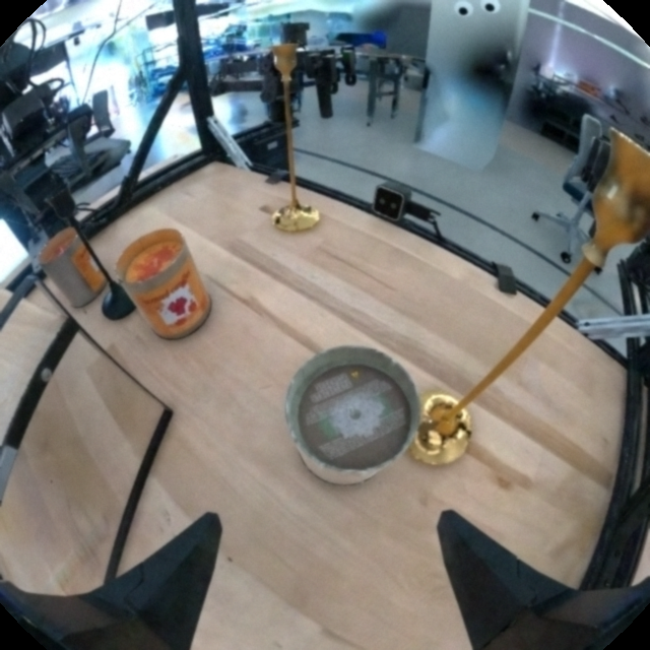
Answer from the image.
Which sits closer to the camera, the stand located at (41, 345) or the orange candle located at (186, 303), in this frame? stand
Which sits closer to the camera, the gold candle stick holder located at (622, 219) or the black candle stick holder located at (65, 207), in this frame? gold candle stick holder
Which sits closer to the camera, the point at (504, 468) or the point at (247, 266), in this frame? point at (504, 468)
Which sits closer to the camera, the point at (288, 522) or the point at (243, 397), in this frame? point at (288, 522)
Tell me how far into the scene the point at (539, 465) sits, measured from the camera. In meters, please. Digits only. 0.203
From where this photo was taken, how far away is the point at (151, 387) in meters? Digits only. 0.253
Report the depth value at the point at (615, 456). In meters, please. Digits only. 0.191
